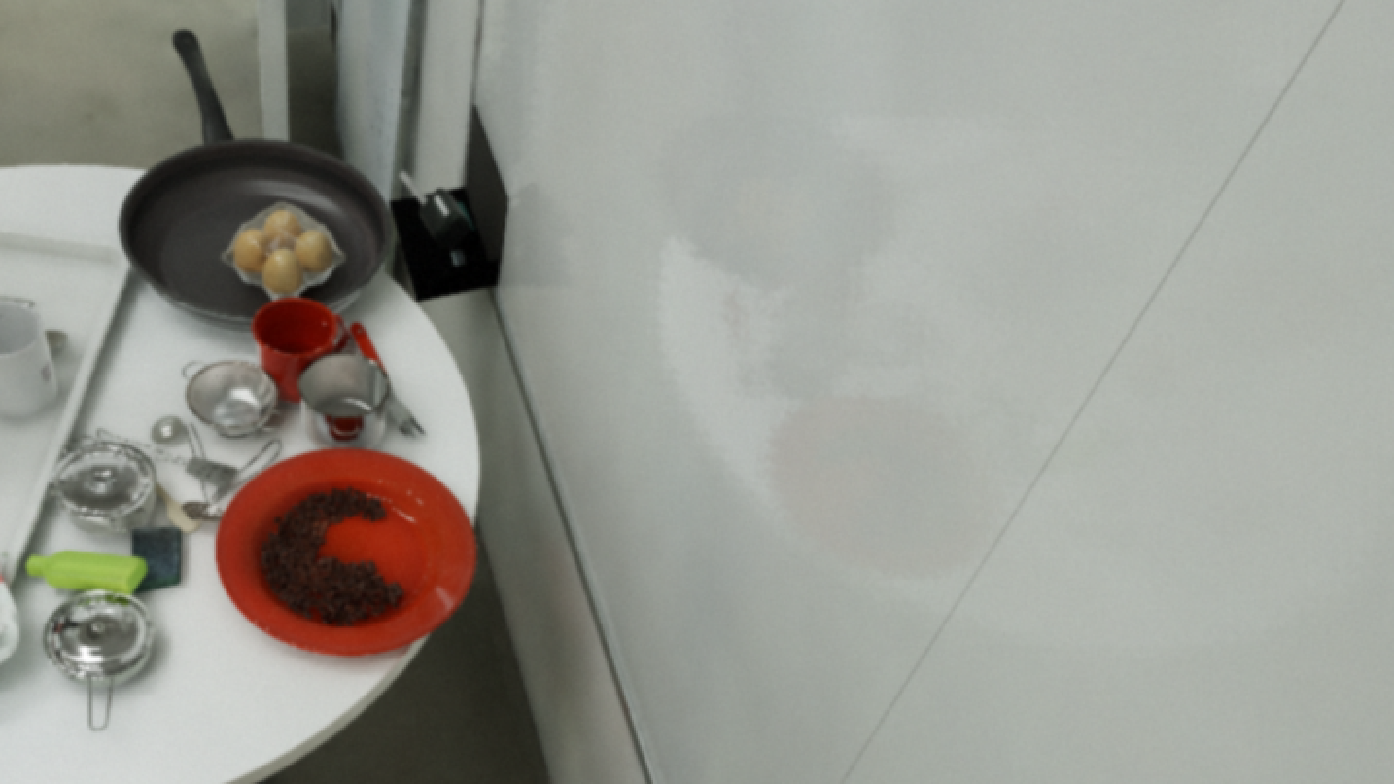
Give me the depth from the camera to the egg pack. 1.56 m
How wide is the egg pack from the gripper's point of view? 0.10 m
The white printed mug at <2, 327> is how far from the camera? 1.45 m
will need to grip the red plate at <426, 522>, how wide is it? 0.26 m
